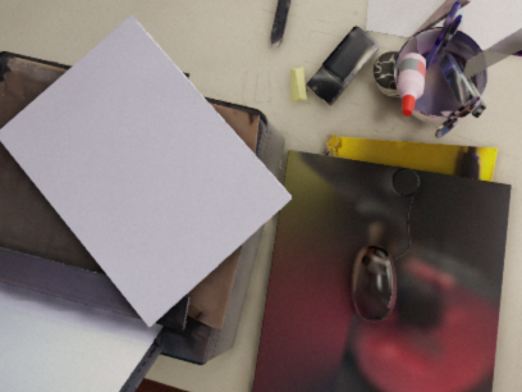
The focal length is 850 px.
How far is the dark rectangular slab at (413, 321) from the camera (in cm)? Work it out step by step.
True size ≈ 29.9 cm
Edges: (266, 299), (497, 334)
Size in the image = √((497 - 266)² + (334 - 299)²) = 234 px
Distance from the camera = focal length × true size / size in the image = 850 × 29.9 / 234 = 108.6 cm
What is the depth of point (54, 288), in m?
0.992
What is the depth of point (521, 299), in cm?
110.3
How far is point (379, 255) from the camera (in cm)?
108.0
